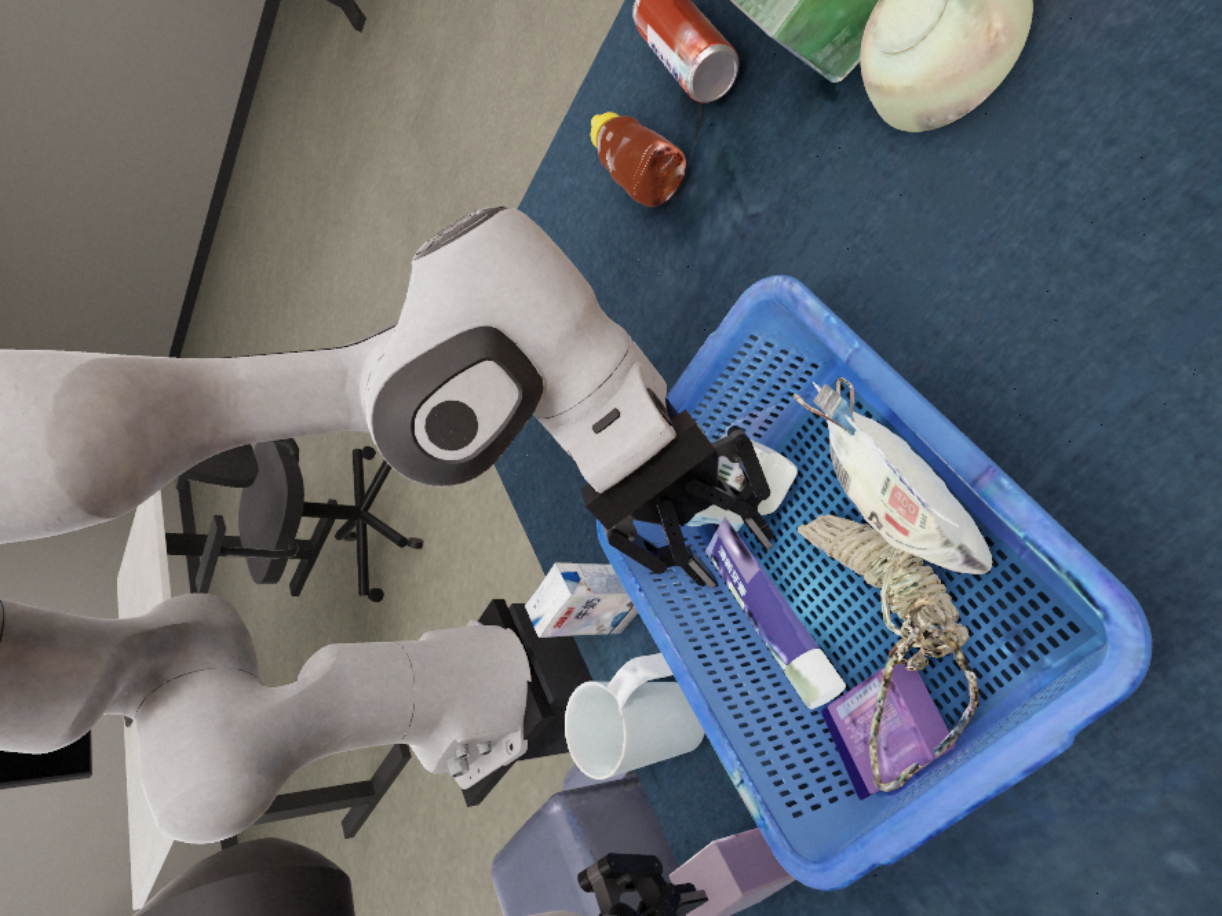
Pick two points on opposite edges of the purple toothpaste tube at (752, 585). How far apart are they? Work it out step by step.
True size ~ 12.7 cm
Edge pixels: (716, 531), (799, 656)
Size in pixels = sqrt((799 - 716)**2 + (656 - 531)**2) = 150 px
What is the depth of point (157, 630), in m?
0.670
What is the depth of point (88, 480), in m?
0.416
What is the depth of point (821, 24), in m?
0.579
